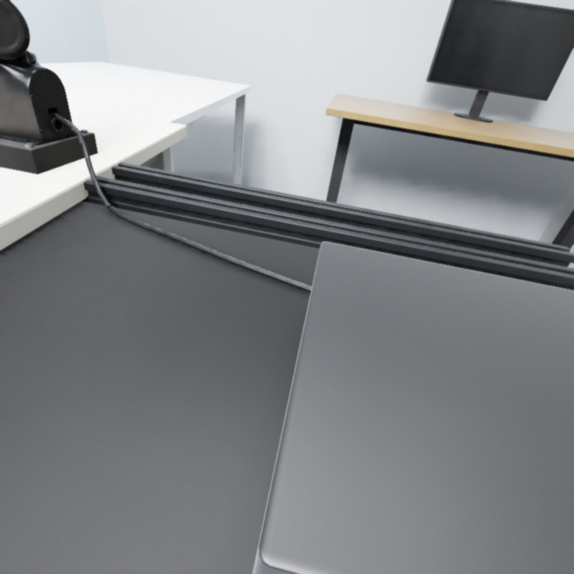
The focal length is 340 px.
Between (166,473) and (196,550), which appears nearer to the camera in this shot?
(196,550)

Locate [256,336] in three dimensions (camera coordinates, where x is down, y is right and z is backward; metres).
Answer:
(0.042, -0.025, -0.284)

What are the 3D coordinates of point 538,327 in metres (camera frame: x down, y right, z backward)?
(0.027, 0.168, -0.227)

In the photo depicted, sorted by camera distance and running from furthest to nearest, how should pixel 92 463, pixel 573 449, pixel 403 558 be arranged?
pixel 92 463 → pixel 573 449 → pixel 403 558

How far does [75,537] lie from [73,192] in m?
0.394

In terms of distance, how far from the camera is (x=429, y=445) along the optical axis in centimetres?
14.5

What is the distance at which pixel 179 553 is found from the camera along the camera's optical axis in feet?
0.523

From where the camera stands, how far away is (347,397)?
0.159 meters

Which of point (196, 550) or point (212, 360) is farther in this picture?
point (212, 360)

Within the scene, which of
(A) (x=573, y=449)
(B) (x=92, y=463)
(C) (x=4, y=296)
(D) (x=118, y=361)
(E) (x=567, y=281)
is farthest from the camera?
(E) (x=567, y=281)

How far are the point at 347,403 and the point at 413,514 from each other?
48 millimetres

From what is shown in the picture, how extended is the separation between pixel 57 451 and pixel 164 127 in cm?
71.2

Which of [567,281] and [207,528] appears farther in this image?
[567,281]

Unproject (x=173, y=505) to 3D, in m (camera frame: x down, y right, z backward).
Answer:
(0.113, -0.058, -0.175)

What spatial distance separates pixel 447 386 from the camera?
0.174m

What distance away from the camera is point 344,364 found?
0.580 ft

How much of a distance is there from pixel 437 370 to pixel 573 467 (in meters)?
0.064

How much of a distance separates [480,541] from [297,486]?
65mm

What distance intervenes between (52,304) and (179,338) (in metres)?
0.114

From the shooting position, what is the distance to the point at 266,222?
0.428 m

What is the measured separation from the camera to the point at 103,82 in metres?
1.196

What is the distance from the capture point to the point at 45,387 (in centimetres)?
22.1

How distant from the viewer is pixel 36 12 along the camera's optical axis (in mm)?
1614
